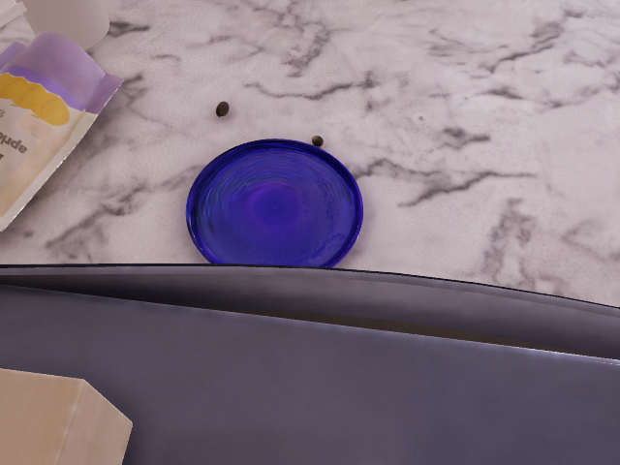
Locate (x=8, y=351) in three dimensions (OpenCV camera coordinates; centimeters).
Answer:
(-6.3, 2.5, 11.5)

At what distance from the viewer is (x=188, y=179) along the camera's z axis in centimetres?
28.7

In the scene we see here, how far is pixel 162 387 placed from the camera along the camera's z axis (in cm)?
11.1

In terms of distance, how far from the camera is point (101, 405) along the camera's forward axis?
7.7 cm

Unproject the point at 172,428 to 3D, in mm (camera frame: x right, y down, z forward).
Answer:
(-27, 39, 107)

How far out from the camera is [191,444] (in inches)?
4.17

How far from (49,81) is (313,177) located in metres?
0.145

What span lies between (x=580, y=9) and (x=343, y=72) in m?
0.176

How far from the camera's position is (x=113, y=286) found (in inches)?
4.96

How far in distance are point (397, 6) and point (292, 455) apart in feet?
1.091

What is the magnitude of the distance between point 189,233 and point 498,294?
0.173 meters

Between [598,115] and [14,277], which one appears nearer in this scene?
[14,277]

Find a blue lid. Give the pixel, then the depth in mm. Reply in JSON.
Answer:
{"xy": [270, 218], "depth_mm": 271}

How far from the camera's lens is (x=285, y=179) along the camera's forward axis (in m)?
0.284

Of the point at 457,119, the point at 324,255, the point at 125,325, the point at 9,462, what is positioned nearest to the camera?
the point at 9,462

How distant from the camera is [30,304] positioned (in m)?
0.120

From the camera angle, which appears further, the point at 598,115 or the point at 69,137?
the point at 598,115

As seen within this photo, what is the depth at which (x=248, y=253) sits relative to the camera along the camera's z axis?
26.1 centimetres
